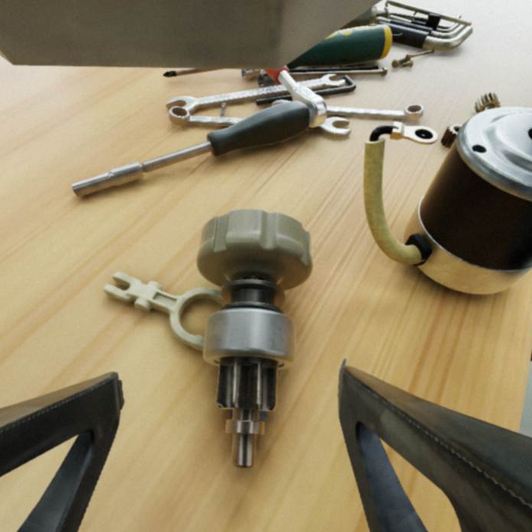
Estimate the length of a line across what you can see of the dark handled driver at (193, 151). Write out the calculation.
Actual size ≈ 19.1 cm
Edges: (74, 191), (309, 113)
Apparent size = √((309 − 74)² + (191 − 113)²) = 248 px
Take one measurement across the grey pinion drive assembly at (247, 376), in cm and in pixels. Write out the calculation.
Actual size ≈ 8.0 cm
Edges: (243, 467), (252, 276)
Apparent size = √((252 − 243)² + (467 − 276)²) = 191 px
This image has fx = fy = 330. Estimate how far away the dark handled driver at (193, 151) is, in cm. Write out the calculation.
Distance from the camera = focal length × actual size / apparent size = 330 × 19.1 / 248 = 25.4 cm
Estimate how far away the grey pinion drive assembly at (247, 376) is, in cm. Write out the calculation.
Distance from the camera = focal length × actual size / apparent size = 330 × 8.0 / 191 = 13.8 cm
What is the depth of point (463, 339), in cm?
18.2
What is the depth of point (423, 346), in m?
0.179
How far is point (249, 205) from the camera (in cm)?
23.9
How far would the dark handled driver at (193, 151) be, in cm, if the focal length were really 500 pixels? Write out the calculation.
Distance from the camera = focal length × actual size / apparent size = 500 × 19.1 / 248 = 38.5 cm
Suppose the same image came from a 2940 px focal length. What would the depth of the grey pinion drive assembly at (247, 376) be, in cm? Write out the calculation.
Distance from the camera = focal length × actual size / apparent size = 2940 × 8.0 / 191 = 123.1 cm
